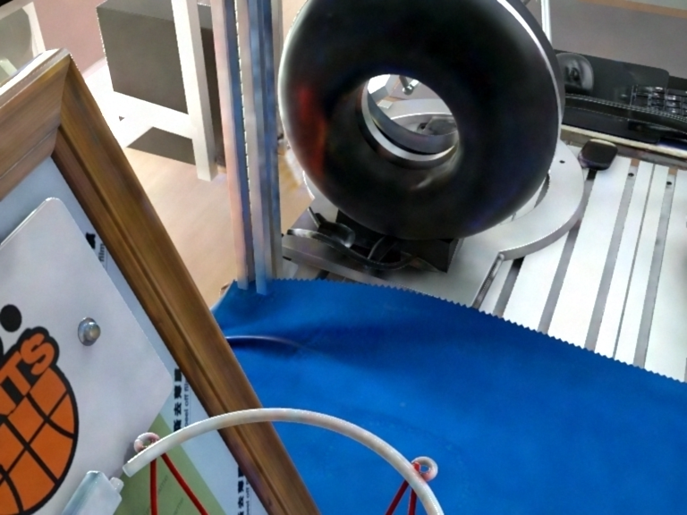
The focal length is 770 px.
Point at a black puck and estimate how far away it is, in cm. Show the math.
Position in the image: (600, 150)
Edge pixels: (580, 149), (613, 160)
Size in the image = sqrt((613 - 580)^2 + (160 - 149)^2) = 35 px
Physical size ≈ 3.7 cm
Distance = focal length * physical size / size in the image = 770 * 3.7 / 35 = 81.4 cm
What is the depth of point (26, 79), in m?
0.288
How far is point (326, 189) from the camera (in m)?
0.697
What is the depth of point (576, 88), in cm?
94.7
